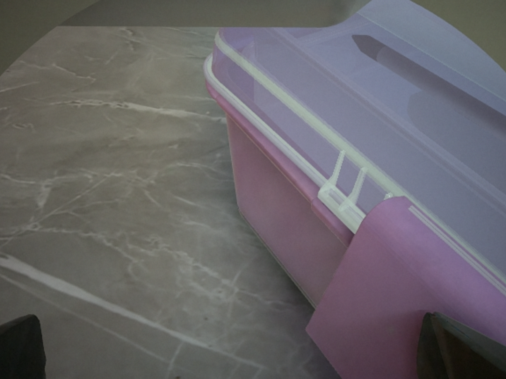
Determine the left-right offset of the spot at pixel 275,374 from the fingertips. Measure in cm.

1.2 cm to the right

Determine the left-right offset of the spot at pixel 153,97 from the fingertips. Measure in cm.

5.5 cm to the left

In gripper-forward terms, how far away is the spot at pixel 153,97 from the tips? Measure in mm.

225 mm

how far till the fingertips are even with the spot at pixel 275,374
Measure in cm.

6.3 cm

